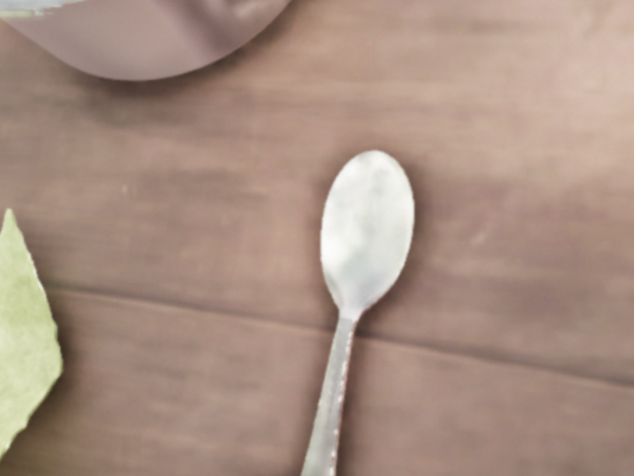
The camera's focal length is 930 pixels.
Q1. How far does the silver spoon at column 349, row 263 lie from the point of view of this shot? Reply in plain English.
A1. The camera is separated from the silver spoon at column 349, row 263 by 0.306 m.

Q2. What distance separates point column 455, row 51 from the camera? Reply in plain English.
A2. The z-distance from the camera to point column 455, row 51 is 0.321 m.

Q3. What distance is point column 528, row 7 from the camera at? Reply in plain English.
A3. Along the camera's viewing axis, point column 528, row 7 is 0.318 m out.

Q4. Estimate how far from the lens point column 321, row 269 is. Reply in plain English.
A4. Relative to the camera, point column 321, row 269 sits at a depth of 0.311 m.

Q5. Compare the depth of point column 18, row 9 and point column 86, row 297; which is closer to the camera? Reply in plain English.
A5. Out of point column 18, row 9 and point column 86, row 297, closest to the camera is point column 18, row 9.

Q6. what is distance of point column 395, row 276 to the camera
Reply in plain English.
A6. The camera depth at point column 395, row 276 is 0.295 m.

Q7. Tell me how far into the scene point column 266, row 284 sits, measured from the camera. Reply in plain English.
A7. Point column 266, row 284 is at a depth of 0.314 m.

